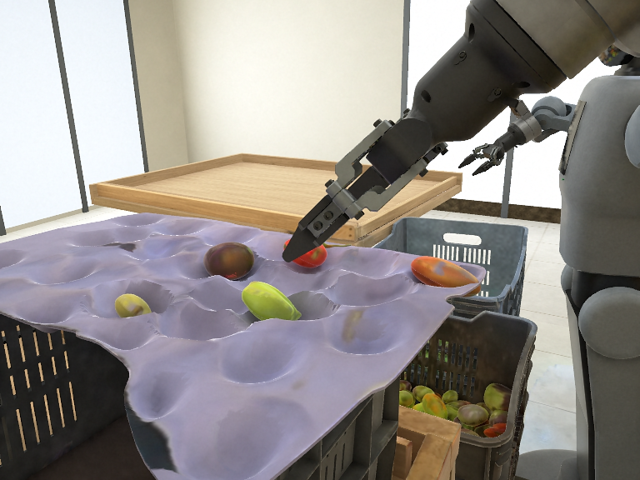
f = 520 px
<question>Is the spot at pixel (501, 396) located more distant from the camera compared to the spot at pixel (95, 407)? True or false?</question>
<answer>true</answer>
<question>What's the camera's distance to the black crate at (508, 348)?</question>
<answer>39.3 in</answer>
<question>distance camera the lime green pepper at (277, 306)</question>
<answer>15.9 in</answer>
<question>The brownish-purple oval fruit at (221, 258) is it farther from camera than the spot at pixel (393, 192)? True or false?</question>
<answer>true</answer>
<question>what is distance of the spot at pixel (207, 333) to the camera</question>
<answer>16.4 in</answer>
<question>The spot at pixel (261, 450) is how far from the camera?</question>
<answer>10.3 in</answer>
